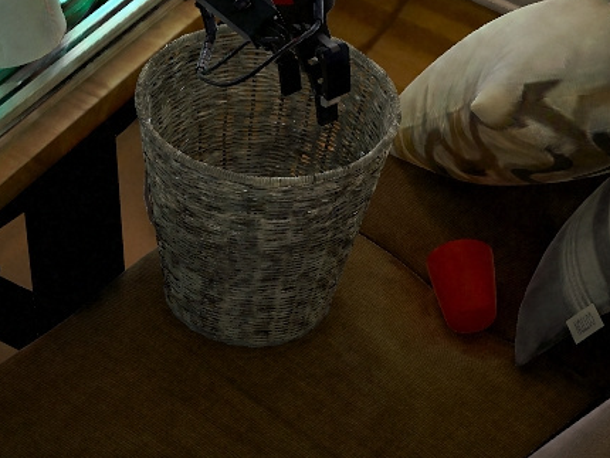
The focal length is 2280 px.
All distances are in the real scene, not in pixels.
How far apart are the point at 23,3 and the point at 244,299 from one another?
397 mm

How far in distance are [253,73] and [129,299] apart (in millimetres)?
551

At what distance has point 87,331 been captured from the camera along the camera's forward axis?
2.56 meters

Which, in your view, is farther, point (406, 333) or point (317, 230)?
point (406, 333)

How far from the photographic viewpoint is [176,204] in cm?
239.2

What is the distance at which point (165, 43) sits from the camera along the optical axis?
2.53m

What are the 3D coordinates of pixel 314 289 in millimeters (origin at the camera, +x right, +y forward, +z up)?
(10, 2489, -66)

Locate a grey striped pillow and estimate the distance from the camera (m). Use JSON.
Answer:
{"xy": [578, 292], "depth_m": 2.473}

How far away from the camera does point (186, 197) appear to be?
2.37 metres

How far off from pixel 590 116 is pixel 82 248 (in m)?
0.58

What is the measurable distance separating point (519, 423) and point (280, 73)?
0.46 meters

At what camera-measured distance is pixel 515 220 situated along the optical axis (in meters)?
2.68

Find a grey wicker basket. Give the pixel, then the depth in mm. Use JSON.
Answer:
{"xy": [353, 182], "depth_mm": 2369}

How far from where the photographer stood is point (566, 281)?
98.02 inches

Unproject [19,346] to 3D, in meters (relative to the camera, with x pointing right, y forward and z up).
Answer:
(-0.344, 2.747, -0.142)

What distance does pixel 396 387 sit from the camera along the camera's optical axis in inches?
97.47

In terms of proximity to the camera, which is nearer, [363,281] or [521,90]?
[521,90]

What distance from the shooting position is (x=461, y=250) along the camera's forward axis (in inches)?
101.57
